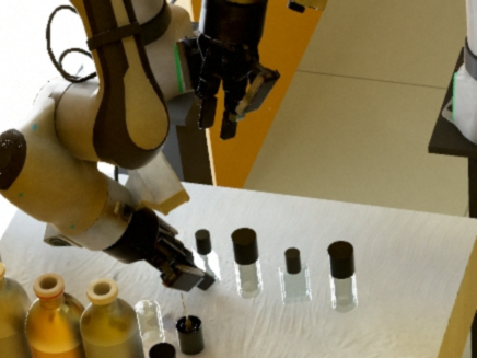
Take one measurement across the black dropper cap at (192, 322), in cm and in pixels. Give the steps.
Actual size ≈ 3.1 cm
Edge pixels: (176, 325), (201, 321)
Apparent size = √((201 − 176)² + (325 − 321)²) = 25 px
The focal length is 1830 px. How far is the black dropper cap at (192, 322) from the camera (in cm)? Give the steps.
Depth = focal length × actual size ÷ apparent size = 1830 × 3.1 ÷ 25 = 226.9 cm
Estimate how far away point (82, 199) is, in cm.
212.2
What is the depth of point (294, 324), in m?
2.257
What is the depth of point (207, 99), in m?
2.160
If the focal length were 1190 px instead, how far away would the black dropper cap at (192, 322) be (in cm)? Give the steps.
Depth = focal length × actual size ÷ apparent size = 1190 × 3.1 ÷ 25 = 147.6 cm
